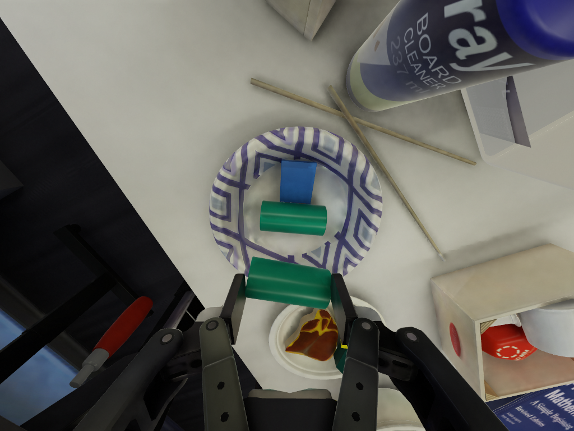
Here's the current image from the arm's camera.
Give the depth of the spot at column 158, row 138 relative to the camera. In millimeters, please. 187 millimeters
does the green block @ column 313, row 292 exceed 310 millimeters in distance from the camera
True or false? false
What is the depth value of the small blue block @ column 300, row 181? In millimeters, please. 180 millimeters
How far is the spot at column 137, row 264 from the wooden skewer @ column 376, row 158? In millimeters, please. 1332 millimeters
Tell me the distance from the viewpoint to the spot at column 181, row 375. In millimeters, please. 93 millimeters
